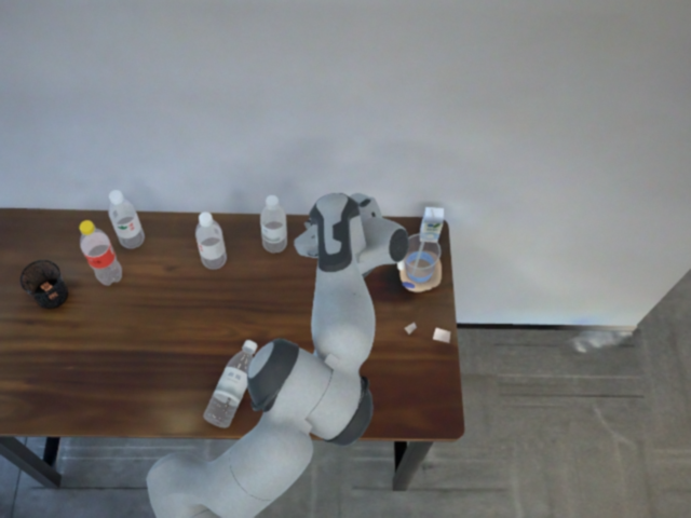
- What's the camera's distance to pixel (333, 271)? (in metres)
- 1.34 m
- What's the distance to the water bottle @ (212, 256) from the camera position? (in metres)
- 1.88 m
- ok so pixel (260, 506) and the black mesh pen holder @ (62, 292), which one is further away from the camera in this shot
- the black mesh pen holder @ (62, 292)
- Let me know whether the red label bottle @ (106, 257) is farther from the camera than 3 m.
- no
